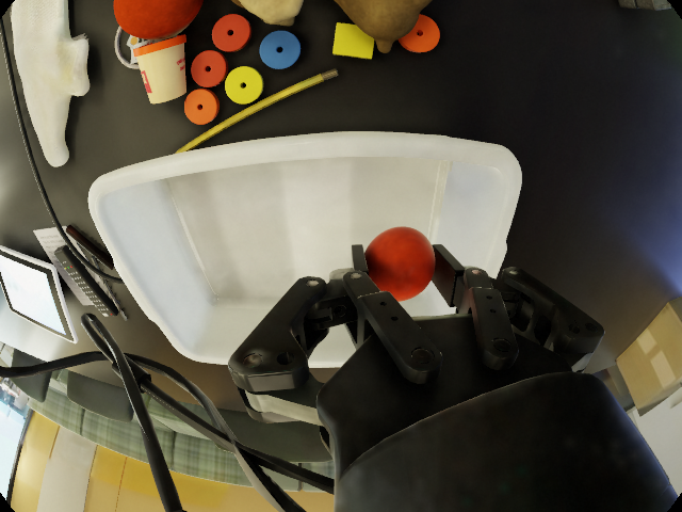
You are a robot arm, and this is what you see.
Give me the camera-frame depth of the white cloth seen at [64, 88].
about 15.5 cm
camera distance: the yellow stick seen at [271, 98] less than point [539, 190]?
yes
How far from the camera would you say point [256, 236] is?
about 32.3 cm
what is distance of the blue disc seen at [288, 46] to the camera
about 19.1 cm
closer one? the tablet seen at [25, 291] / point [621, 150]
point [621, 150]
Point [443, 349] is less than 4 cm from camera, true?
no
